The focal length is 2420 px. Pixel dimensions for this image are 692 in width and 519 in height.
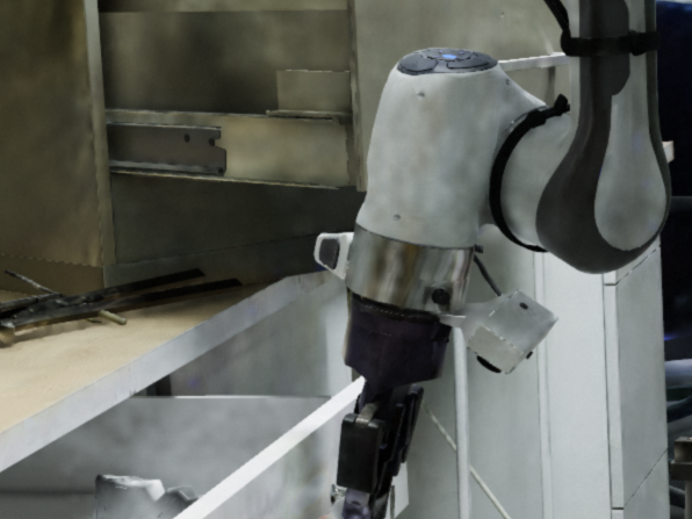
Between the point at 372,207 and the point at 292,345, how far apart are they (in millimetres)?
804

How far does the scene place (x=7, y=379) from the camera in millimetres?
1920

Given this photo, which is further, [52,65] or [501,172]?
[52,65]

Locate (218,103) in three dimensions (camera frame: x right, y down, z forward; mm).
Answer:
(-112, -137, 2136)

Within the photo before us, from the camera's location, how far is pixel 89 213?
2270mm

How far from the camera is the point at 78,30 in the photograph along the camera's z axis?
7.363ft

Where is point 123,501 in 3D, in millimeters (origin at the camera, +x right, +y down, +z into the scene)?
(-177, 192, 1916)

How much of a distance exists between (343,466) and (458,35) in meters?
0.469

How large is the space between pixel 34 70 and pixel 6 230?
0.176 meters

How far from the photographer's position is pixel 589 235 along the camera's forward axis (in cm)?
166.2

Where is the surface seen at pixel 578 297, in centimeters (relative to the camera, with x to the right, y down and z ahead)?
(31.7, 5.2, 329.5)

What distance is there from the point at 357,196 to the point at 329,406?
1.928ft

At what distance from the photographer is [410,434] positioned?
1809 mm

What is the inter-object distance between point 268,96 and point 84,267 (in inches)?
12.38

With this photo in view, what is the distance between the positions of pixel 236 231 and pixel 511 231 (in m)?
0.655

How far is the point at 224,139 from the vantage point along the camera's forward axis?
6.998 ft

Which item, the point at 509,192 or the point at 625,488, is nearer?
the point at 509,192

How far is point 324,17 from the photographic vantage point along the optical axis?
200.6cm

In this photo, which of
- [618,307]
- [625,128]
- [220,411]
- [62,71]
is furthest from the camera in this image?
[618,307]

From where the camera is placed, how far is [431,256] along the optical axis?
1694 millimetres

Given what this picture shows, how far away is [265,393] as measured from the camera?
7.893ft

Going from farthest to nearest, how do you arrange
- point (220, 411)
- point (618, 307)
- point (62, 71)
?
point (618, 307) → point (62, 71) → point (220, 411)
